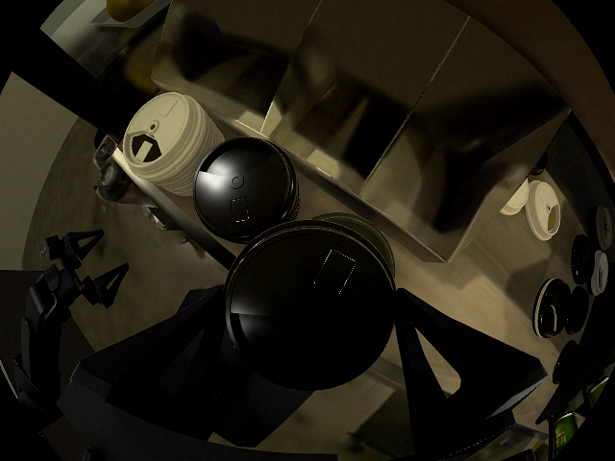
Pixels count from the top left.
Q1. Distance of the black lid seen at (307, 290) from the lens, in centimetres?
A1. That's 10.2 centimetres.

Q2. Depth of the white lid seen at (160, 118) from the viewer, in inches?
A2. The white lid seen at (160, 118) sits about 6.5 inches away.

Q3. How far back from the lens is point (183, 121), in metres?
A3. Maybe 0.164 metres.

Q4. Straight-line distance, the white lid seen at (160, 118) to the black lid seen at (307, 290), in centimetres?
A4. approx 19.8 centimetres

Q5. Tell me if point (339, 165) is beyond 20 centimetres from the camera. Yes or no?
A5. yes

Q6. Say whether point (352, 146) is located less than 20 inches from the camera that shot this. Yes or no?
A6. yes

